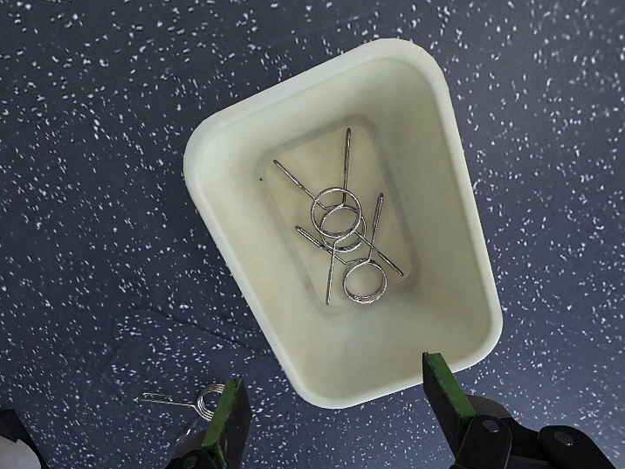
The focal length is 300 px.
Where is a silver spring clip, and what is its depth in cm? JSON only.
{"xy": [365, 300], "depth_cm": 39.7}
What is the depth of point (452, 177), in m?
0.23
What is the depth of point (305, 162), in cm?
35.7
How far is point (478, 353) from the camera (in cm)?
27.0
